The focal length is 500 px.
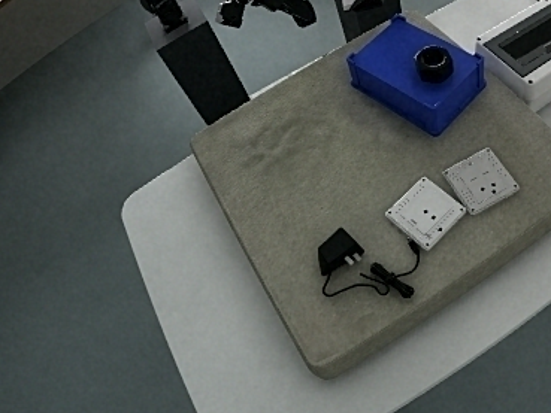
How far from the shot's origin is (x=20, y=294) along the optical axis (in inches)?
73.35

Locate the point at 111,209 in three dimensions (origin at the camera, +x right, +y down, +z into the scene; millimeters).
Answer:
(-648, 13, 1908)

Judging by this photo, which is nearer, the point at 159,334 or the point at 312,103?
the point at 312,103

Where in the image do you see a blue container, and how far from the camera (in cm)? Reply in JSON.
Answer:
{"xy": [377, 64], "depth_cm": 78.0}

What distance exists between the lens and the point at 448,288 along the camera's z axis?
0.64 metres

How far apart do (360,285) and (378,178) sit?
17.6 cm

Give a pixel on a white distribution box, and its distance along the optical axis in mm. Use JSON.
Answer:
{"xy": [514, 54], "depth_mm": 735}

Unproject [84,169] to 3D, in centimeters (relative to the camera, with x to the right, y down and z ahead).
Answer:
(-83.2, -16.0, 207.3)

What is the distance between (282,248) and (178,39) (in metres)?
0.64

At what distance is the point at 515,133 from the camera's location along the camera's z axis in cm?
71.0

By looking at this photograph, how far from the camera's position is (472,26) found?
3.000ft

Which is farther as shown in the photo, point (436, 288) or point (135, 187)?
point (135, 187)

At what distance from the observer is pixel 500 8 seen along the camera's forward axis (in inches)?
36.05

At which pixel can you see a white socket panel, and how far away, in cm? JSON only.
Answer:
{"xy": [478, 191], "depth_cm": 67.7}

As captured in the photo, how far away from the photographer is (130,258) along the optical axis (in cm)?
176.4

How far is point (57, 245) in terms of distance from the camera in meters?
1.92

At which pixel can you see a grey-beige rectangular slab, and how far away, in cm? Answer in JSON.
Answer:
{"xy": [294, 148], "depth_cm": 82.6}

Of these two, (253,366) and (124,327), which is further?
(124,327)

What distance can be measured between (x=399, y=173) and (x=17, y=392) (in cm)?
166.4

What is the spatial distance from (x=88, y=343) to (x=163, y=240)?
97.8cm

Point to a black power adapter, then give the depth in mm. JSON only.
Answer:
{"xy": [329, 255], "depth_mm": 681}

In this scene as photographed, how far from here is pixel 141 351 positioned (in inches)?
61.98
